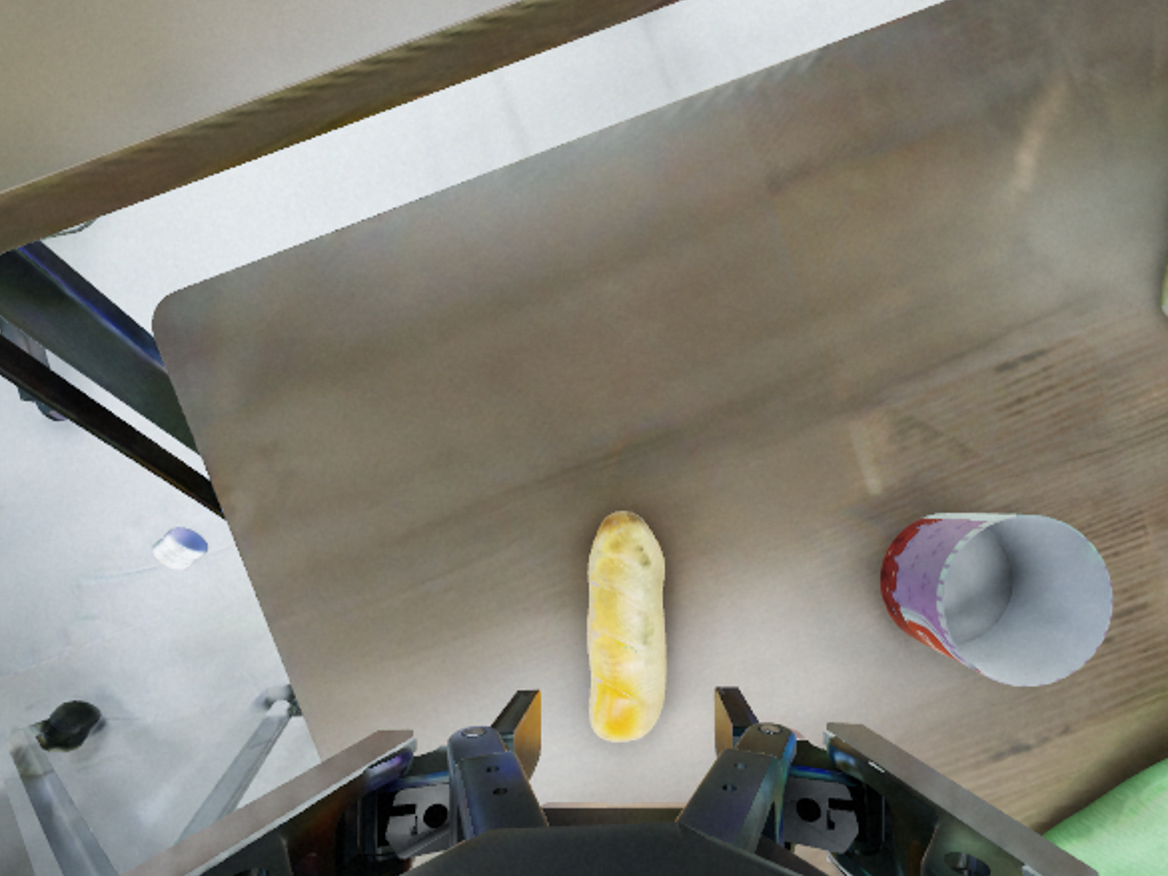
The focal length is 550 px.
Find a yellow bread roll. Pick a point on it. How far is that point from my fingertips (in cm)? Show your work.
Where the fingertips would meet: at (628, 715), depth ≈ 17.8 cm
Yellow bread roll: at (629, 539), depth ≈ 23.1 cm
Ahead = object depth - fingertip depth = 23.1 - 17.8 = 5.3 cm
Right of the fingertips ≈ -0.1 cm
Down from the fingertips ≈ -5.4 cm
Total distance = √(ahead² + right² + down²) = √(5.3² + (-0.1)² + (-5.4)²) = 7.6 cm
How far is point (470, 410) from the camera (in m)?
0.253
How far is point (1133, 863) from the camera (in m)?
0.235
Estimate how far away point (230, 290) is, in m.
0.251
